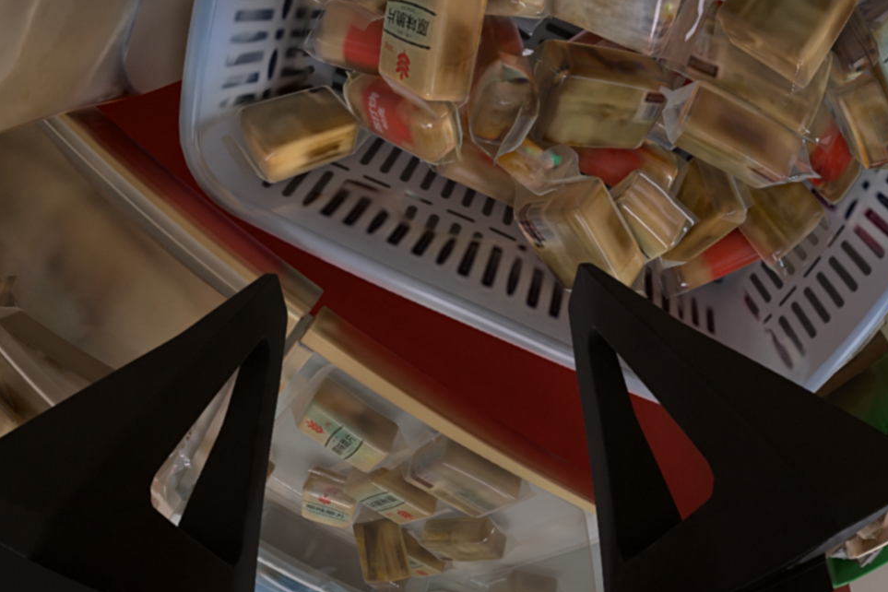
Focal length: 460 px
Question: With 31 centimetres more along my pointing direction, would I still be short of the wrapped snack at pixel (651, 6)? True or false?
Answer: False.

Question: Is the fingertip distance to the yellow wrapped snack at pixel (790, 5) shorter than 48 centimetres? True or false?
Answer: True.

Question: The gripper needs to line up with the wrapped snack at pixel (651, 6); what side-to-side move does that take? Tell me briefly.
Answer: Roughly 10.5 centimetres right for the wrapped snack at pixel (651, 6).

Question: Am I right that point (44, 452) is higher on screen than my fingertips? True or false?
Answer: False.

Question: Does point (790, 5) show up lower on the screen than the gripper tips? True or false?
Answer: False.

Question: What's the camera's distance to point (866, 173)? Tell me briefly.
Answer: Looks like 20.8 centimetres.

